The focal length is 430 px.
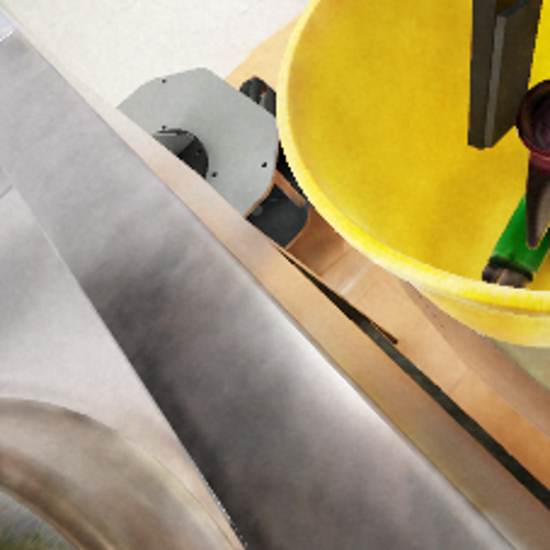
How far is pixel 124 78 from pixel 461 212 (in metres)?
1.83

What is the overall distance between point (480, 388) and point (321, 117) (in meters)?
0.82

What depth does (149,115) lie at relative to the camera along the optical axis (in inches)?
42.87

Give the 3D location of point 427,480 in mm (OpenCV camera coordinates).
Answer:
(40, 52, 108)

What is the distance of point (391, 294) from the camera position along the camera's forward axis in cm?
96.0

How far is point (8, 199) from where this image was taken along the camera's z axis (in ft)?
1.03

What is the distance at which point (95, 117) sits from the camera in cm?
23.6

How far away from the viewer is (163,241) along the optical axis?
0.18 m

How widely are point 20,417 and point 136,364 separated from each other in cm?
9.4

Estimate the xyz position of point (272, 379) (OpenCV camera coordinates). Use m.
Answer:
(0.003, 0.031, 0.141)

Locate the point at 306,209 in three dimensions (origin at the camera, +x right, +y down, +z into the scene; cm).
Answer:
(8.7, -15.1, 97.4)

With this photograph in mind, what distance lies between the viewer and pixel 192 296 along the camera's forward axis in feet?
0.55

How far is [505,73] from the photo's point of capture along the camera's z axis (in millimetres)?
117

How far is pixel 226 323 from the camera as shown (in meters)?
0.16

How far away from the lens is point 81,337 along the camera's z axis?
9.59 inches

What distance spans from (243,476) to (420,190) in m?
0.15
